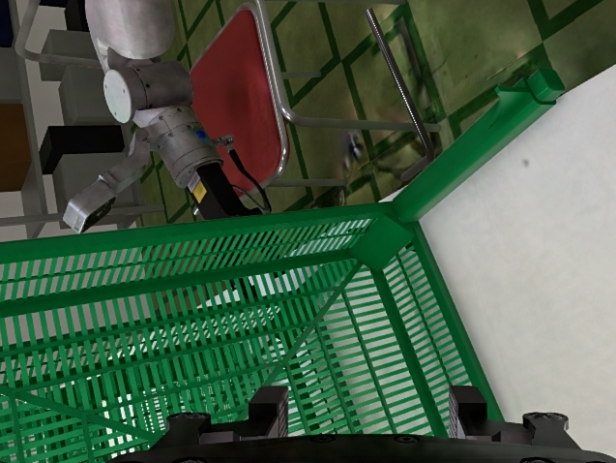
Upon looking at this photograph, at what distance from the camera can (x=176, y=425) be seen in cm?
15.1

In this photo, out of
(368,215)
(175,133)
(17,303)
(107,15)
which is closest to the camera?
(17,303)

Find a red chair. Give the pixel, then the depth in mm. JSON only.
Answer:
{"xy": [257, 95], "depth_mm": 1385}

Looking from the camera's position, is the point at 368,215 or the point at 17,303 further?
the point at 368,215

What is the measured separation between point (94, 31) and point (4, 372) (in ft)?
1.160

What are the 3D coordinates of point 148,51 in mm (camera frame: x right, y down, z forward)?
(-164, -187, 680)

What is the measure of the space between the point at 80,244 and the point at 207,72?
49.44 inches

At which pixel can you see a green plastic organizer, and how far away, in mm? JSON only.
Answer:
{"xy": [379, 244], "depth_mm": 541}

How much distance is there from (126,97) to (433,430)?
46.6 centimetres

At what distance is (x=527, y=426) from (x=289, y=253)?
375mm

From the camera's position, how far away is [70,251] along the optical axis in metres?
0.399

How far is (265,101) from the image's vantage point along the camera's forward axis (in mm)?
1359

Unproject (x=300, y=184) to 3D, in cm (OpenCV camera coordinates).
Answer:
(-1.9, -13.3, 182.1)

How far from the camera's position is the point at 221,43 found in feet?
4.941

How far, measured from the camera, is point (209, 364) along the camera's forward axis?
0.460 metres

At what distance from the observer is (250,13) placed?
4.564ft

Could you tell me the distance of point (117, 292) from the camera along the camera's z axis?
1.492 feet

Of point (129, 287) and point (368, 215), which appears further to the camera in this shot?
point (368, 215)

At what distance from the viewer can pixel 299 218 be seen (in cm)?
48.0
